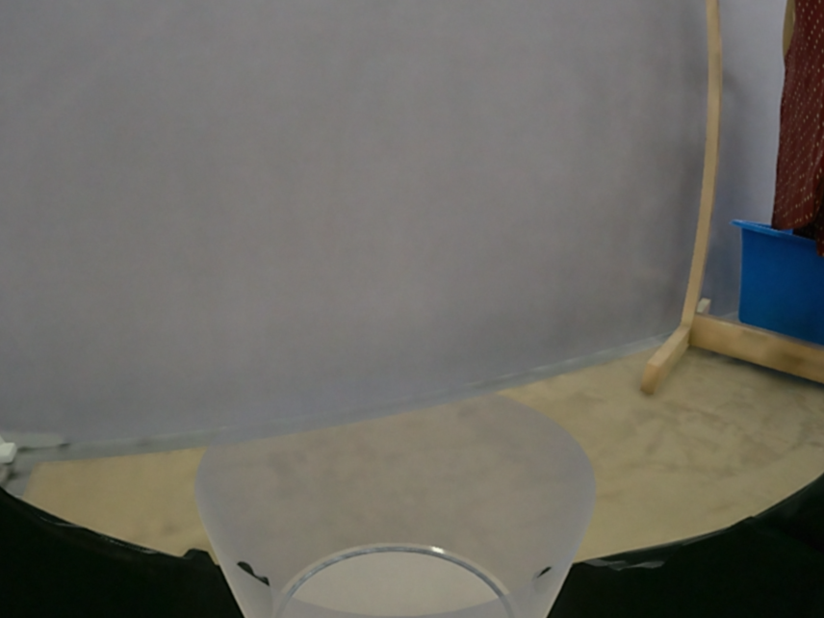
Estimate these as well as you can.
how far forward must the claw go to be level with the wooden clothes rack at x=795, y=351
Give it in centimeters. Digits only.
23.6

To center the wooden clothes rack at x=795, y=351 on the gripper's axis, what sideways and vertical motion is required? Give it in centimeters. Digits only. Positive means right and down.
36.6, 2.9

